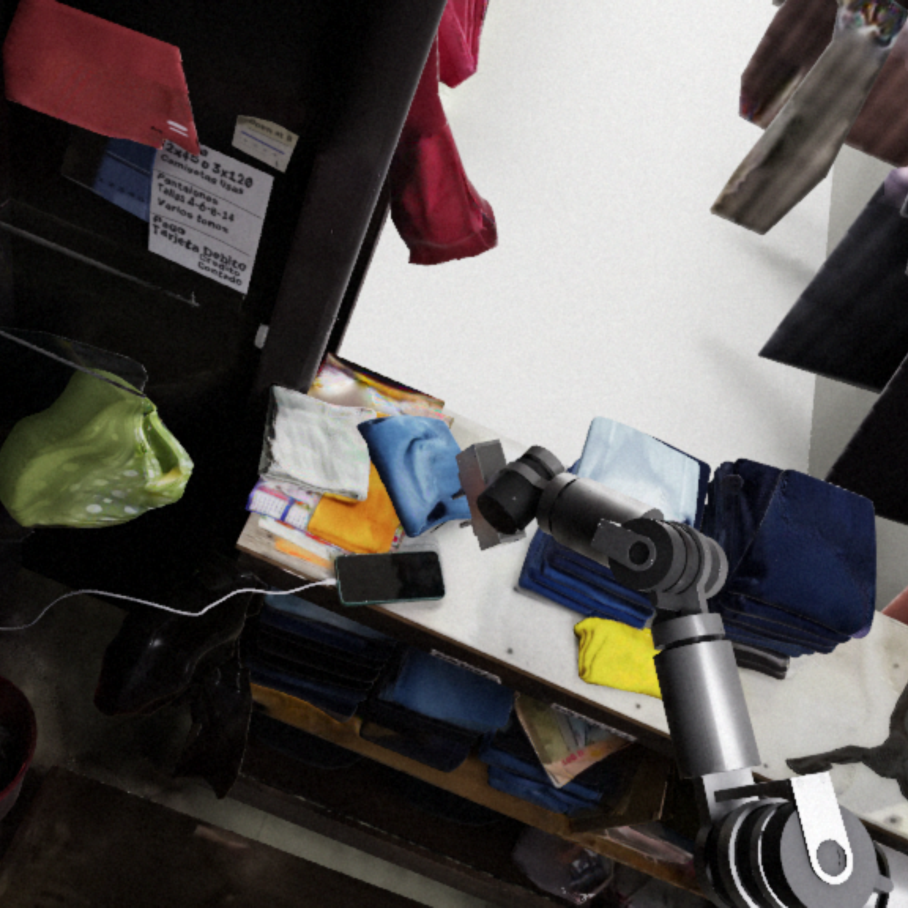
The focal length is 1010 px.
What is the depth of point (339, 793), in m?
2.27
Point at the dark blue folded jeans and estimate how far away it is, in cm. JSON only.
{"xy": [823, 565], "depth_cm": 149.0}
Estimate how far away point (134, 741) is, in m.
2.45
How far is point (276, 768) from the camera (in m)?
2.25
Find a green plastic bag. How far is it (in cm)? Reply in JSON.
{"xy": [76, 457], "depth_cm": 144.3}
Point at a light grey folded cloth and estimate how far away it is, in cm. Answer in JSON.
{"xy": [319, 434], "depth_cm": 158.7}
